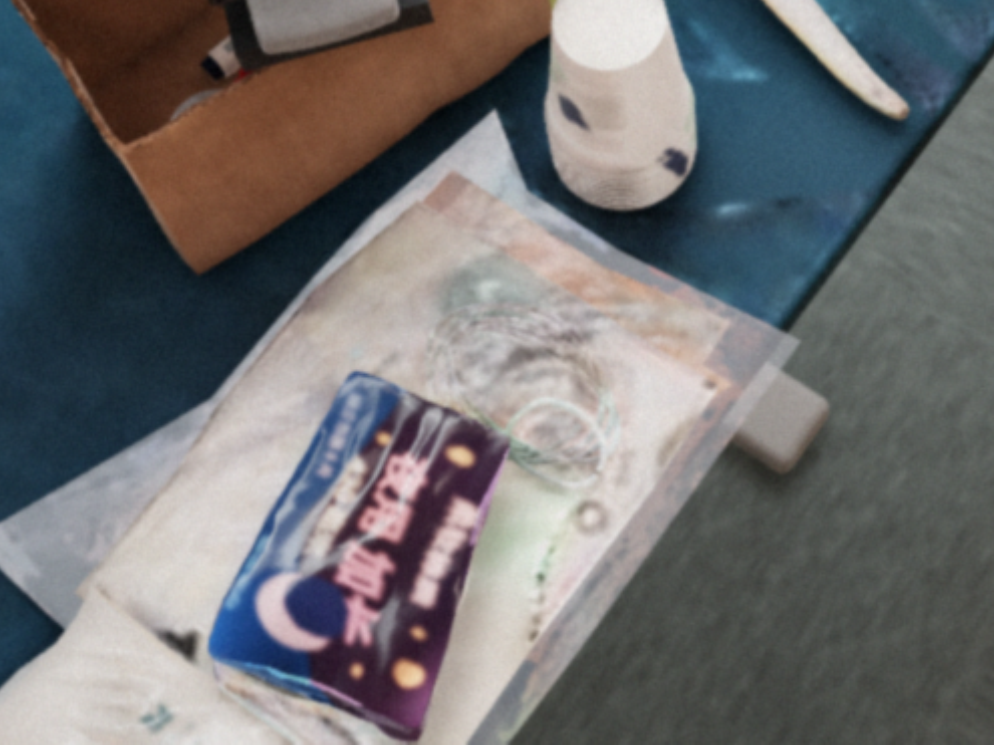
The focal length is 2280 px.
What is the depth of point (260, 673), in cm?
105.8
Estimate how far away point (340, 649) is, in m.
1.05
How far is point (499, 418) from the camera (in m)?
1.12
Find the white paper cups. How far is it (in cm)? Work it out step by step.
Pixel: (635, 89)
Endpoints: (546, 93), (690, 85)
Size in the image = √((690 − 546)² + (93 − 85)²) = 144 px
Actual size ≈ 7.2 cm
Depth = focal length × actual size ÷ size in the image = 2280 × 7.2 ÷ 144 = 114.0 cm
